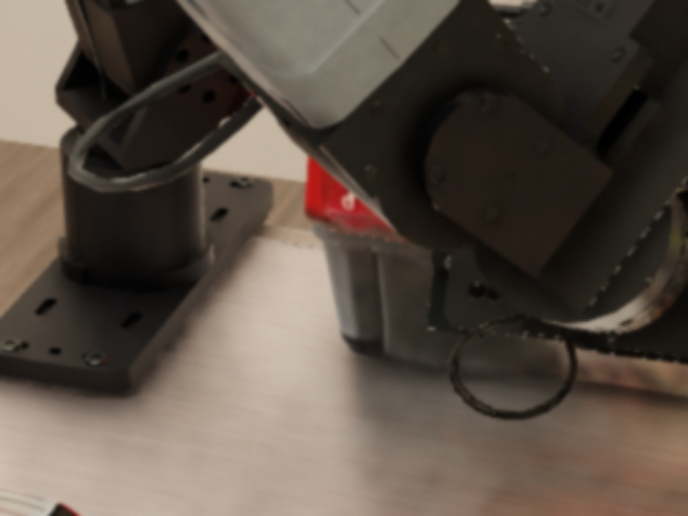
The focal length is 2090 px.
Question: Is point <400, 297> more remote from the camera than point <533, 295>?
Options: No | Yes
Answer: Yes

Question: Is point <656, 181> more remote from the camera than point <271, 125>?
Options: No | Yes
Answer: No

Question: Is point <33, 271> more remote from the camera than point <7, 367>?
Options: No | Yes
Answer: Yes

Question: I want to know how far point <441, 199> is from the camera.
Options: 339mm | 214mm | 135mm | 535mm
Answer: 535mm

